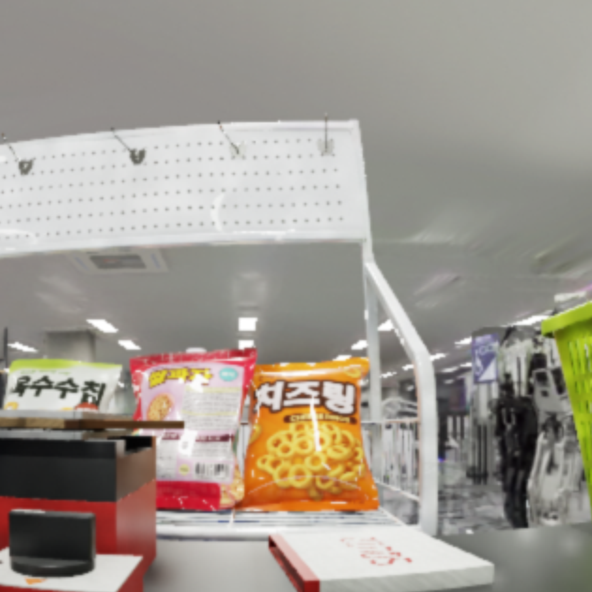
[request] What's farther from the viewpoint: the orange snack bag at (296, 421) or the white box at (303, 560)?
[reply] the orange snack bag
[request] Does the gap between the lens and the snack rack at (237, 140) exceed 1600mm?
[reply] no
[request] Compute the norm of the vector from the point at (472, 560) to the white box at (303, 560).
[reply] ~106mm
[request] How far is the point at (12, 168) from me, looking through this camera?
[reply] ~818mm
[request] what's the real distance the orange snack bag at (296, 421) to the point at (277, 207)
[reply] ~308mm
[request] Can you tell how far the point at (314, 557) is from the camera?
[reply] ~351mm
